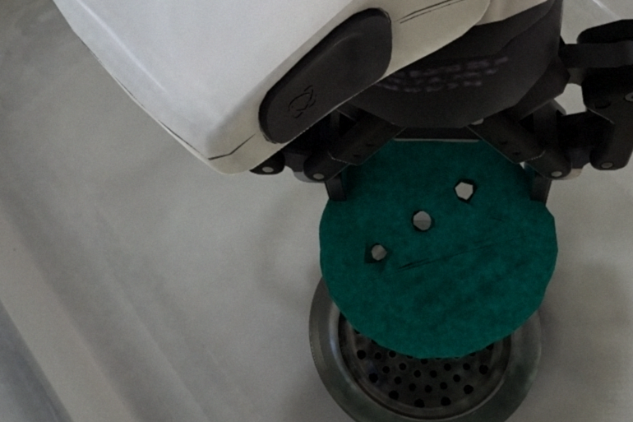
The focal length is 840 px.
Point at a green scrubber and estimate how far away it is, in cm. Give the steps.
Location: (503, 278)
Opposite edges: (319, 248), (558, 250)
Span in pixels = sqrt((558 - 319)^2 + (250 - 248)^2) = 239 px
True span: about 9.6 cm
Distance from the camera = focal length * true span / span in pixels = 840 * 9.6 / 239 = 33.7 cm
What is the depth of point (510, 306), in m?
0.335
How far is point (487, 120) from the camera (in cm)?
27.3
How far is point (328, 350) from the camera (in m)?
0.405
